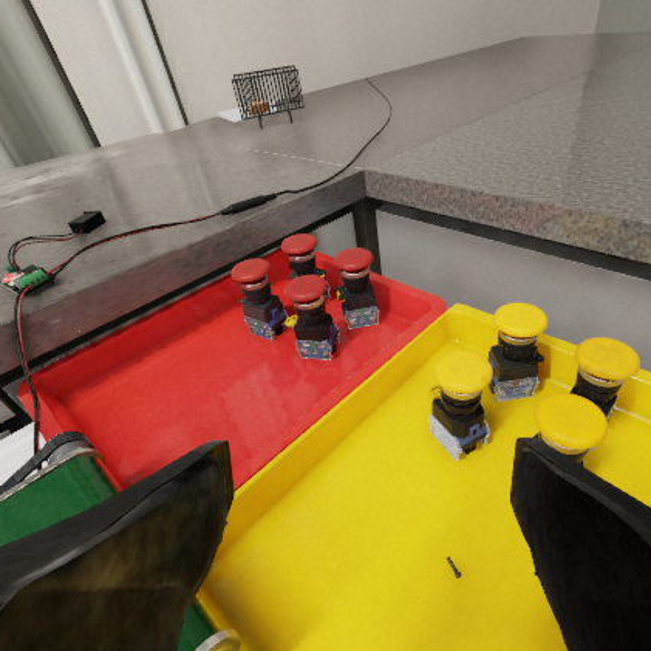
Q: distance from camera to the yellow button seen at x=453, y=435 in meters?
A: 0.269m
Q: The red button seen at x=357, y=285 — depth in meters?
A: 0.394m
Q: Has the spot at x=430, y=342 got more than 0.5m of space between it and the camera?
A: no
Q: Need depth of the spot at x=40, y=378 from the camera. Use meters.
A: 0.400m
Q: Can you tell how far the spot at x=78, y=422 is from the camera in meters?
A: 0.383m
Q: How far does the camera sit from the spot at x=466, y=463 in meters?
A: 0.275m
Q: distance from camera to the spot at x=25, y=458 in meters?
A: 0.367m
